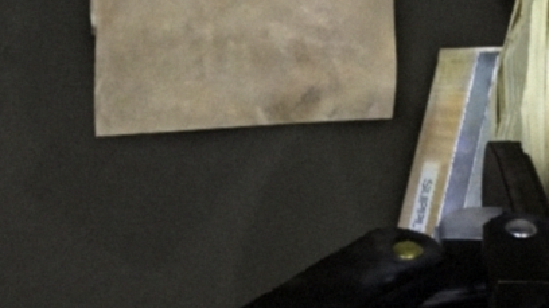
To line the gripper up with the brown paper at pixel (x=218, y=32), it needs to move 4 inches left.
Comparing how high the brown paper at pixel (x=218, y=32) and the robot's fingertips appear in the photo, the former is higher.
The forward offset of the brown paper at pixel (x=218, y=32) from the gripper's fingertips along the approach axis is 8 inches.
